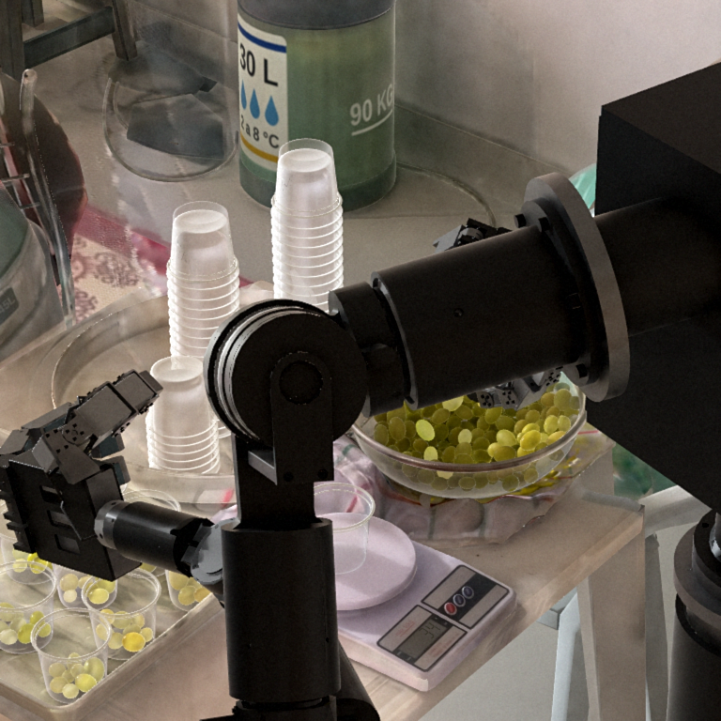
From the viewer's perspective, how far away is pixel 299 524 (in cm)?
176.8

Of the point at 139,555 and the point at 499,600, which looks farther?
the point at 499,600

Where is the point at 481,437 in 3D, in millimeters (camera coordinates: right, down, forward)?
(127, 81, 2578)

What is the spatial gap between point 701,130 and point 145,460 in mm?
1013

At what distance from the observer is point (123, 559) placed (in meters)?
2.132

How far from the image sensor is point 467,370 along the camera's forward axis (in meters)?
1.692

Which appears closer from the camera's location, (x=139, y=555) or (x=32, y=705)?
(x=139, y=555)

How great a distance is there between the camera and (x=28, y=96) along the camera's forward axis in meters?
2.868

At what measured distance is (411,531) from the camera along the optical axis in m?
2.491

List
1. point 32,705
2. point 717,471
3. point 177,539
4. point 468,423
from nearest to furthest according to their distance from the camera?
point 717,471 → point 177,539 → point 32,705 → point 468,423

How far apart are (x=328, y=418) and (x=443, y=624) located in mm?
741

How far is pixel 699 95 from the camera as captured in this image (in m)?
1.792

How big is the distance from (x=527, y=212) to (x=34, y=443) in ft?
2.270

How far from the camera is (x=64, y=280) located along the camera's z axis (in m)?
2.945

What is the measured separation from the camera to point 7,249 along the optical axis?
280.5 centimetres

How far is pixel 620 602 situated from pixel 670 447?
31.12 inches

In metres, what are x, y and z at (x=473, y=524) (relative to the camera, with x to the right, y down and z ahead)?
(0.115, 0.167, 2.483)
